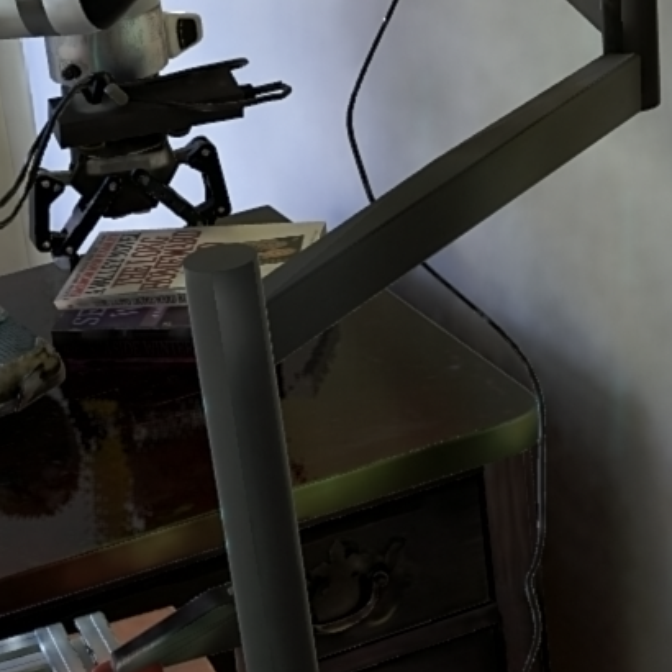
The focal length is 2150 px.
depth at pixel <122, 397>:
1.48 m.
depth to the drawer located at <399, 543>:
1.39 m.
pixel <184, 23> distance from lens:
1.60 m.
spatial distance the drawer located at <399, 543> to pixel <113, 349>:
0.27 m.
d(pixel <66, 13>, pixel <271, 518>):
0.78 m.
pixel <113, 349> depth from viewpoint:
1.53 m.
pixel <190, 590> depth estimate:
1.34 m.
